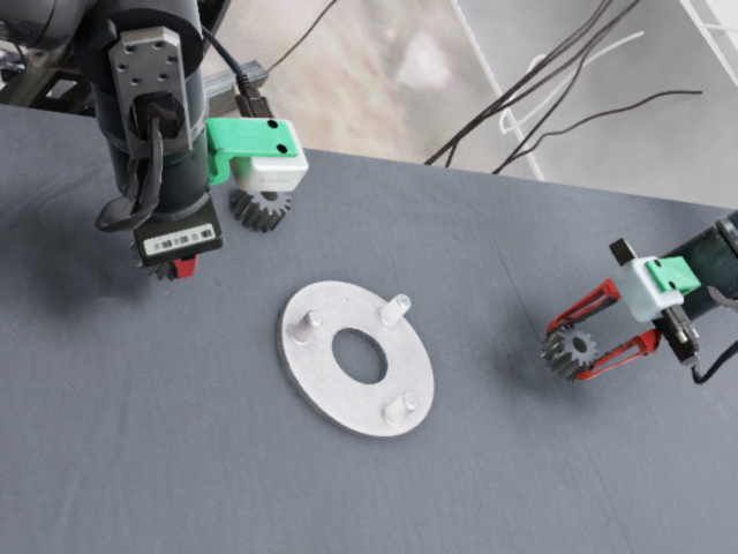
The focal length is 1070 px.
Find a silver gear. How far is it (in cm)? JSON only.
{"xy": [567, 339], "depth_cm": 87.7}
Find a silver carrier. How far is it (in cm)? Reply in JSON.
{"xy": [324, 301], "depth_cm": 83.5}
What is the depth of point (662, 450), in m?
0.954
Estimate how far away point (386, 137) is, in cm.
259.8
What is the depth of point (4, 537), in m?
0.608
